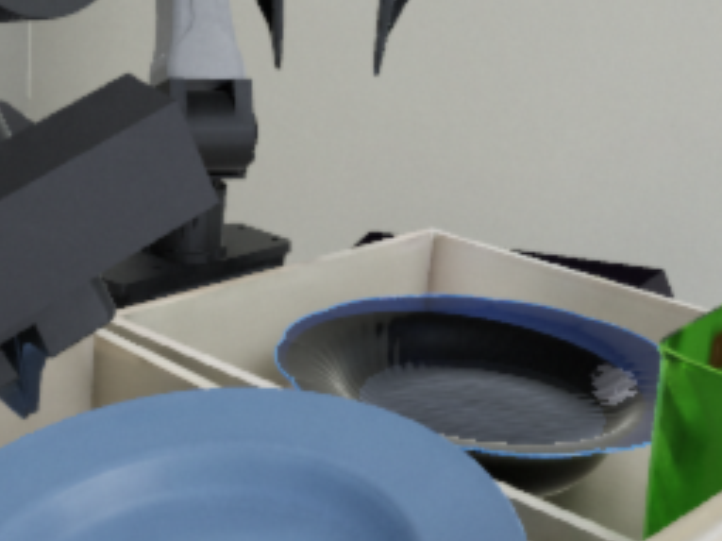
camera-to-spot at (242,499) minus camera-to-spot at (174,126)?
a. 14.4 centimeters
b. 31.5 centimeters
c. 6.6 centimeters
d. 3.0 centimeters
b
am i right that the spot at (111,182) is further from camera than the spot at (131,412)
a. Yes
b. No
b
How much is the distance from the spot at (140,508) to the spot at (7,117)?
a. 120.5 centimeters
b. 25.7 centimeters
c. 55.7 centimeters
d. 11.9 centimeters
b
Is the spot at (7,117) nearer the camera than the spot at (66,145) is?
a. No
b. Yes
a
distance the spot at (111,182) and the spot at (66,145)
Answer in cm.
1.2 centimeters
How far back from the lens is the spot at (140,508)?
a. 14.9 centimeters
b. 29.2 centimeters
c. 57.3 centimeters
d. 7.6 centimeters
c
